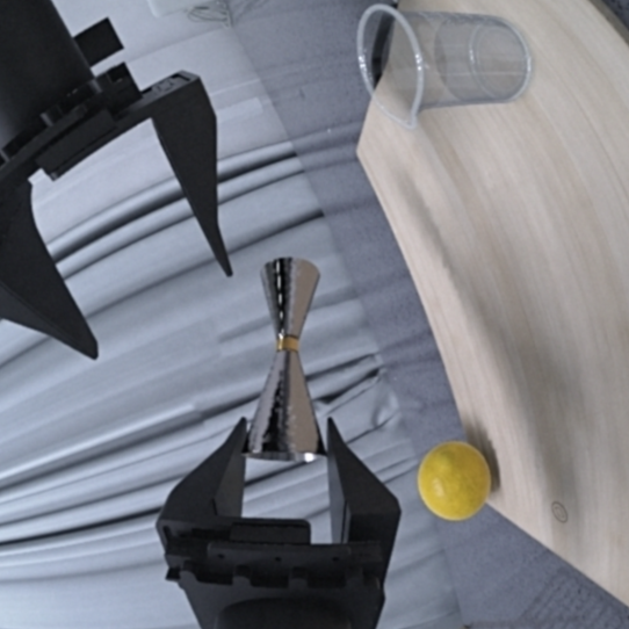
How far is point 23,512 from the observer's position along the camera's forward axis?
570 millimetres

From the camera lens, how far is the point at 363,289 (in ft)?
1.988

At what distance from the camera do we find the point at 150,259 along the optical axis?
26.59 inches

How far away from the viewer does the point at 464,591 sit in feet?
1.611

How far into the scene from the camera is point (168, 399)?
2.075 ft

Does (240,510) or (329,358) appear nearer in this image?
(240,510)

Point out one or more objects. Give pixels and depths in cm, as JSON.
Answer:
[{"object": "silver metal jigger", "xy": [289, 403], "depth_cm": 17.5}, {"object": "clear glass beaker", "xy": [456, 45], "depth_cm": 9.6}, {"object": "yellow lemon", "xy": [457, 470], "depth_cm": 24.8}]

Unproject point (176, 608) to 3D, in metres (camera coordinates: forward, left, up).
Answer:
(0.543, 0.298, -0.622)

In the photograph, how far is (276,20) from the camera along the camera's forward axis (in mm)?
436

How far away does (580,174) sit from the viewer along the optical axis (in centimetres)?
10.9

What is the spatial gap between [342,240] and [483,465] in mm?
457

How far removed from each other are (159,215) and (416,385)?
599 millimetres

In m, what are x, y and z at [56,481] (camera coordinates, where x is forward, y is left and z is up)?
(0.584, 0.573, -0.347)

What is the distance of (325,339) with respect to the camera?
0.664m

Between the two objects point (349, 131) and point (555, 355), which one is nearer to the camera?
point (555, 355)

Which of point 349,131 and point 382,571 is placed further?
point 349,131

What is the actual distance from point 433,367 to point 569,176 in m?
0.313

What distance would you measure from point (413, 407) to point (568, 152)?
0.481m
